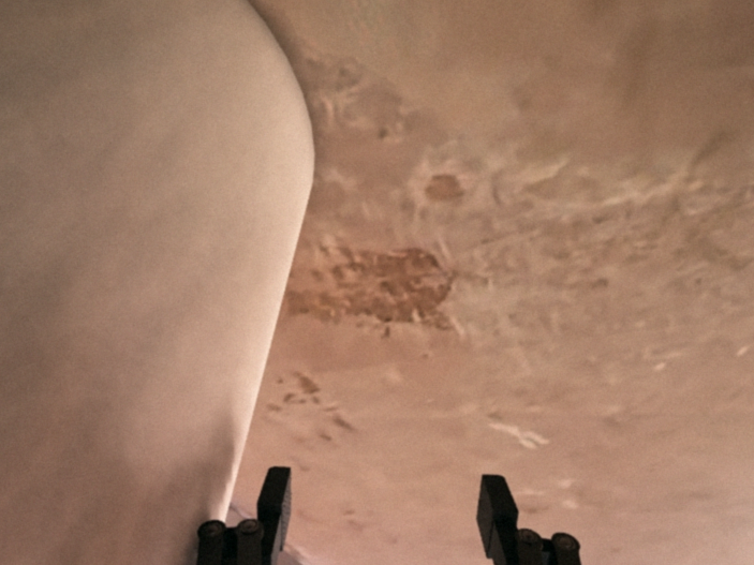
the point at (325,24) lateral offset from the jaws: 3cm to the left
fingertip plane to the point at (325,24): 13cm
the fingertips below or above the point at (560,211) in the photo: Below
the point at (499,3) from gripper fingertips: 21cm
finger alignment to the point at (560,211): 11cm to the right / 7cm up
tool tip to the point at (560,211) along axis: 16cm
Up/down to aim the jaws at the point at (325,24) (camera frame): Up
